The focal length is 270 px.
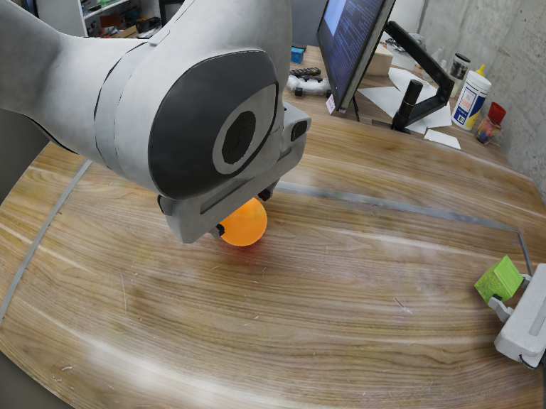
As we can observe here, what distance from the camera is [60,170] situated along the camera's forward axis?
0.488 metres

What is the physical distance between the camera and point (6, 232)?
0.376 meters

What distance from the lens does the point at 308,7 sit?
129.2cm

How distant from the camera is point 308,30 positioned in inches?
55.19

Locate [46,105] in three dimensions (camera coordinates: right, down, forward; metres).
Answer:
(-0.151, -0.066, 0.126)

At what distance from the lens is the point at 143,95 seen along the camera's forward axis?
106mm

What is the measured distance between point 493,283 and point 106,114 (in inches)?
19.45

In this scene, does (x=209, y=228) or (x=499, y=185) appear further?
(x=499, y=185)

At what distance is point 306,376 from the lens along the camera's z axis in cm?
30.1

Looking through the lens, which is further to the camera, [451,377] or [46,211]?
[46,211]

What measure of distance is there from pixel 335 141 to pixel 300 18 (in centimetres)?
125.0

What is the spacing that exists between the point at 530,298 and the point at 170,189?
1.583ft

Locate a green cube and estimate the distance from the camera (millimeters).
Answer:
[504,275], 295 millimeters

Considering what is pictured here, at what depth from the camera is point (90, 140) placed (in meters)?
0.127

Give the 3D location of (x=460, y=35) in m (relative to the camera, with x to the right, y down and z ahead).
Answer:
(1.082, -0.980, 1.066)

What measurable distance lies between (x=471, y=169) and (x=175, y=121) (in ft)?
2.450

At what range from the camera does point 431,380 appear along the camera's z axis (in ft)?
0.950

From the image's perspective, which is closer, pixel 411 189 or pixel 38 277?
pixel 38 277
